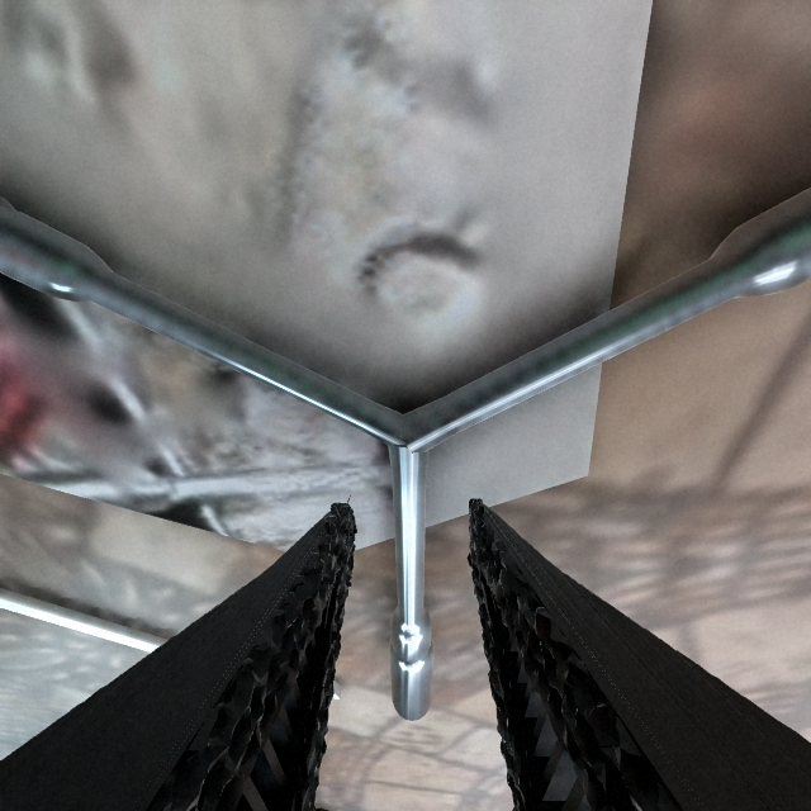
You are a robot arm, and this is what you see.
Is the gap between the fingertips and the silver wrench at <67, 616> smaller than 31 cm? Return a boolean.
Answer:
true
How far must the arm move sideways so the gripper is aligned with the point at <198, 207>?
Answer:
left: 5.4 cm
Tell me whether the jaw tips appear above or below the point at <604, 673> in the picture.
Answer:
above
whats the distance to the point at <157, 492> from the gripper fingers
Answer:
10.0 cm
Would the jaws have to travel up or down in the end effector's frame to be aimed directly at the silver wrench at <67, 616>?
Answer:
down
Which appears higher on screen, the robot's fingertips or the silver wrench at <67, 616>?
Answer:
the robot's fingertips
